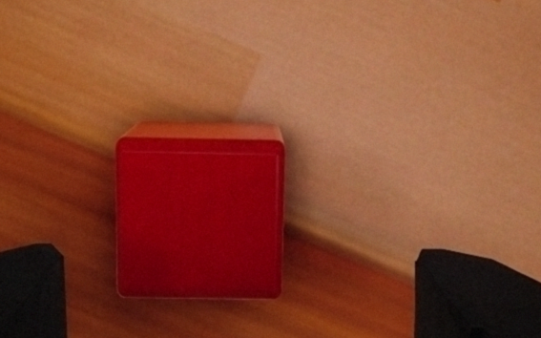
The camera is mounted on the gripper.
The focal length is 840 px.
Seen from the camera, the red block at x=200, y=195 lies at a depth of 0.147 m.
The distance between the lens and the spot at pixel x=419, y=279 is 0.120 m.
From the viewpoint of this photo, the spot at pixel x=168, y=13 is 0.171 m away.
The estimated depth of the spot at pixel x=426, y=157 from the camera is 0.177 m.
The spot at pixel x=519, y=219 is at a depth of 0.179 m.
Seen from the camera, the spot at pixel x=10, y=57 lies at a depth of 0.172 m.
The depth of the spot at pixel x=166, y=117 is 0.174 m.
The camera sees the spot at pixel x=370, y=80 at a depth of 0.174 m.
